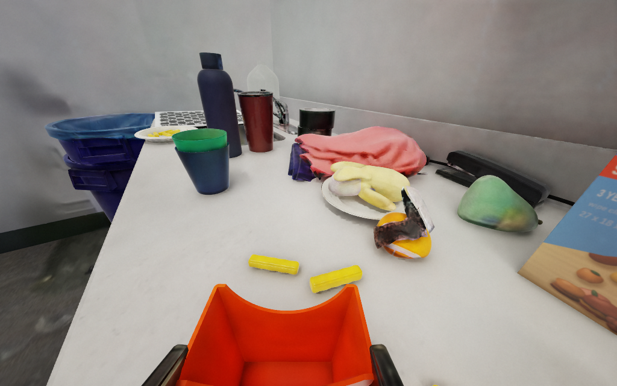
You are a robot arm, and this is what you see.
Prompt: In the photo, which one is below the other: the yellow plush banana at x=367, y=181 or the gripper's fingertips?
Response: The gripper's fingertips.

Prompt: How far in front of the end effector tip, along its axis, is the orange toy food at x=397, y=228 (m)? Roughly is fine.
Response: 0.12m.

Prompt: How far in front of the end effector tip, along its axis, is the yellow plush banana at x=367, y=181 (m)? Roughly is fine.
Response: 0.21m.

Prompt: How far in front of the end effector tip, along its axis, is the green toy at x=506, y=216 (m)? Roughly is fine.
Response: 0.17m.

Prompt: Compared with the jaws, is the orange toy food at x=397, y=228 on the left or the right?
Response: Right.

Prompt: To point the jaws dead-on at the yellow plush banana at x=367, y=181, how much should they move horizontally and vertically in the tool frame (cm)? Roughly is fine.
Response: 10cm to the right, then 8cm up.

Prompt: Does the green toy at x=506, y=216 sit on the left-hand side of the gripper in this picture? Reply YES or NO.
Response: NO.

